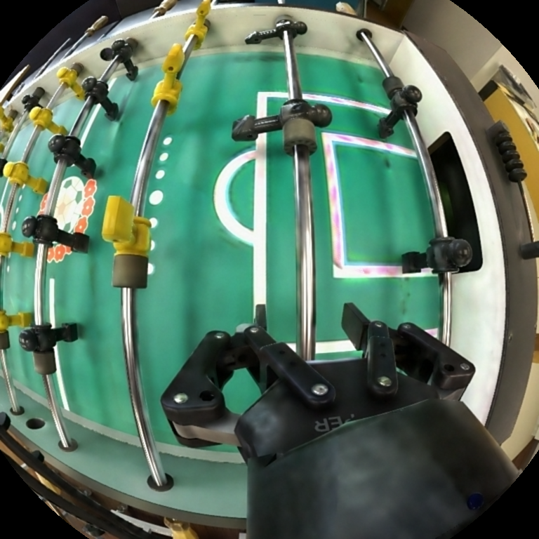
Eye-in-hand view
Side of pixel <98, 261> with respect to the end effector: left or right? left
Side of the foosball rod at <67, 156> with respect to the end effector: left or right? left
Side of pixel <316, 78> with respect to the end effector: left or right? right
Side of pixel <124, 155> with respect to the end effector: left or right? left
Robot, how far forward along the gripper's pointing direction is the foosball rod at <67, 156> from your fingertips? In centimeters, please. 5.5
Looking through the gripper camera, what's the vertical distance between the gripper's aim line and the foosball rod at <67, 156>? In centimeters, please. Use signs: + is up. +17.0
